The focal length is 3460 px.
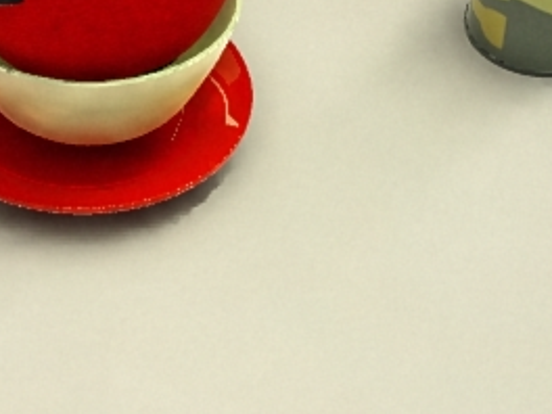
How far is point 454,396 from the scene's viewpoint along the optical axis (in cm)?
89.2

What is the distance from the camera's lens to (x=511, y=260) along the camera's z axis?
931 mm

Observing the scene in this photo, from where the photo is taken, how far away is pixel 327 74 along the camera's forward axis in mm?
981

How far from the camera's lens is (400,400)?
0.89 meters

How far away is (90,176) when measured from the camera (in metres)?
0.94

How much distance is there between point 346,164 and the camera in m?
0.95

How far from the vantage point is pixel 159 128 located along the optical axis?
3.133 ft
